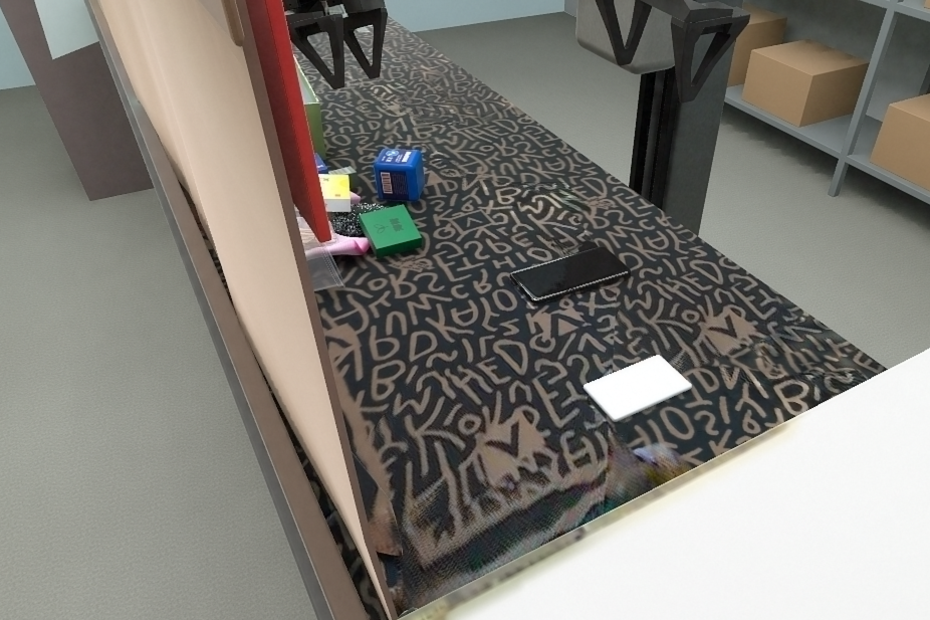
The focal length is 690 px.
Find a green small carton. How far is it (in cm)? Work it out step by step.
Location: (387, 236)
Opposite edges: (366, 237), (414, 224)
Apparent size = √((414 - 366)² + (237 - 224)²) = 50 px
Actual size ≈ 6.1 cm
Depth = focal length × actual size / apparent size = 690 × 6.1 / 50 = 84.2 cm
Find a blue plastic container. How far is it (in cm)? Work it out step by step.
Location: (398, 183)
Opposite edges: (399, 149), (399, 200)
Apparent size = 200 - 149 = 51 px
Actual size ≈ 6.8 cm
Depth = focal length × actual size / apparent size = 690 × 6.8 / 51 = 92.0 cm
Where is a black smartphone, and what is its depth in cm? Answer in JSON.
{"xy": [549, 283], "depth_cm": 79.7}
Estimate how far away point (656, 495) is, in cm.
36.4
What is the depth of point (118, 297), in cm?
197.3
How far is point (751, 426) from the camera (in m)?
0.647
